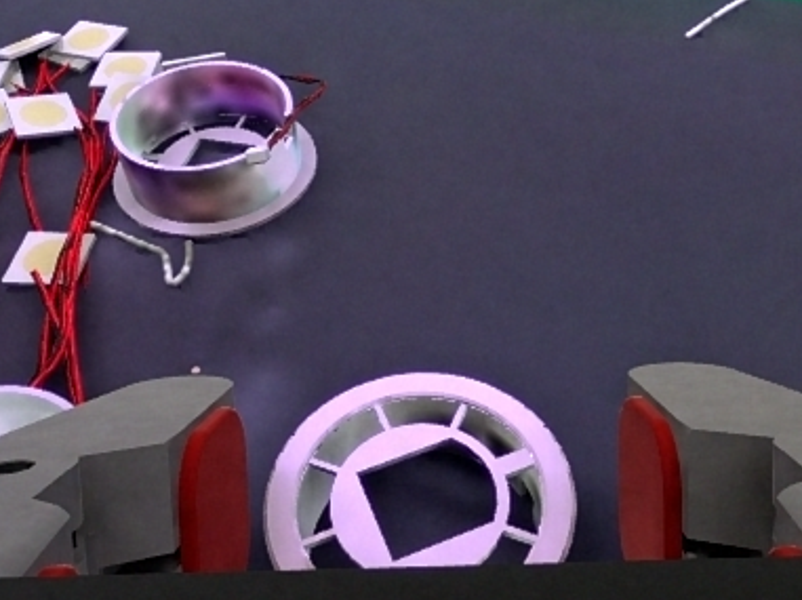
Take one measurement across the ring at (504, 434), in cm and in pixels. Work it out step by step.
True size ≈ 5.6 cm
Edge pixels: (271, 473), (568, 465)
Apparent size = sqrt((568 - 271)^2 + (473 - 465)^2) = 297 px
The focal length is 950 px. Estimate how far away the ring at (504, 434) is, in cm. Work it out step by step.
Distance from the camera = focal length * true size / apparent size = 950 * 5.6 / 297 = 17.9 cm
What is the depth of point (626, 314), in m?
0.232
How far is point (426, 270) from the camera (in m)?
0.245
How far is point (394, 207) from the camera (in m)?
0.262
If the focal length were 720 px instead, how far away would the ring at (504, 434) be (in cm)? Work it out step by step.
Distance from the camera = focal length * true size / apparent size = 720 * 5.6 / 297 = 13.6 cm
